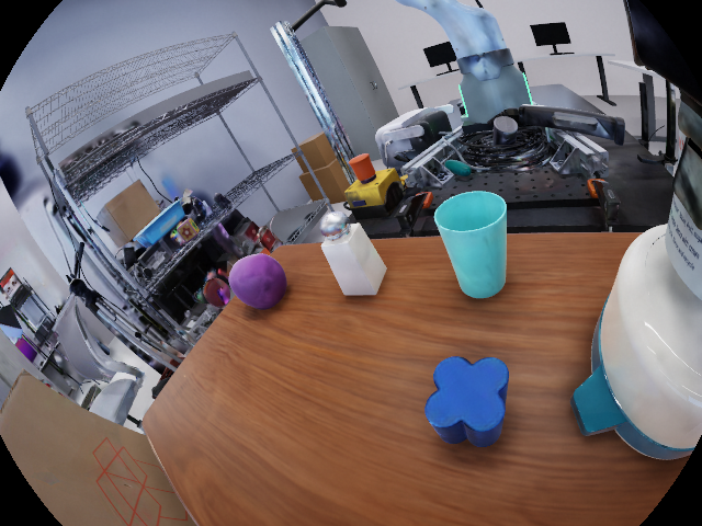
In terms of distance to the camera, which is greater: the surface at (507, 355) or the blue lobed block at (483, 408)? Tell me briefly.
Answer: The surface at (507, 355) is the farther one.
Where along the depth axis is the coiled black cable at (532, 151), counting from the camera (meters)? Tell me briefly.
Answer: Estimated at 0.330 metres.
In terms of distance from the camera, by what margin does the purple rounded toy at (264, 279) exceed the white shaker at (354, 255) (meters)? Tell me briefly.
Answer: It's 0.054 metres farther away.
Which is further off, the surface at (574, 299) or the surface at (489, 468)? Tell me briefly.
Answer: That would be the surface at (574, 299).
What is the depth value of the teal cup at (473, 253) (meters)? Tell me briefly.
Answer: Approximately 0.154 metres.
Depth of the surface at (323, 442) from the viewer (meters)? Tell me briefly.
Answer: 0.149 metres from the camera.
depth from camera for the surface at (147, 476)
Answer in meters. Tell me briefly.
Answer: 0.163 metres, roughly.
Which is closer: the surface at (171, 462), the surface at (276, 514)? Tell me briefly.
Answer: I'd say the surface at (276, 514).
